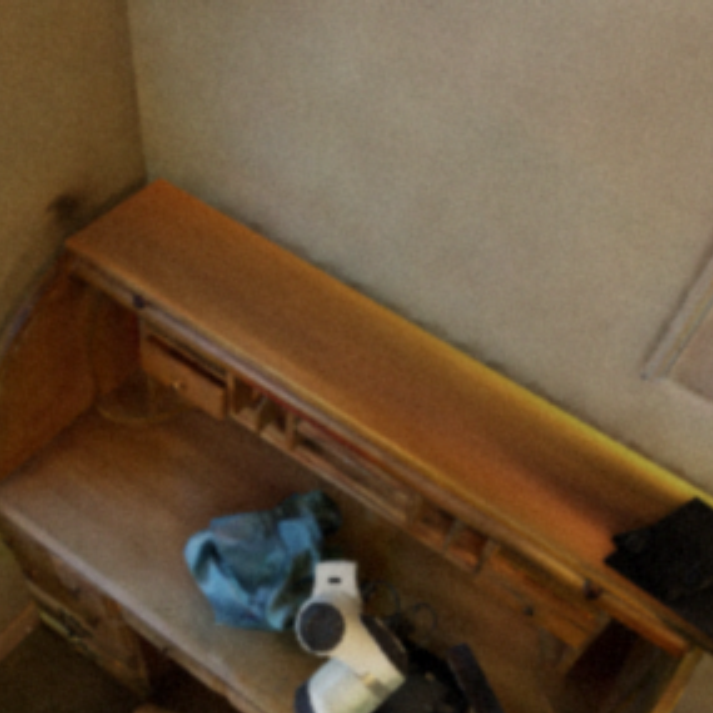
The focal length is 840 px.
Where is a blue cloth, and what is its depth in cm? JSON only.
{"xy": [268, 586], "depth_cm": 151.5}
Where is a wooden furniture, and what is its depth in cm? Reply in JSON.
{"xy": [3, 524], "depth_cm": 169.9}
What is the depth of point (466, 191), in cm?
126.3
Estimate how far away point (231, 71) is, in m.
1.379
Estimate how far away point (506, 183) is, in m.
1.213
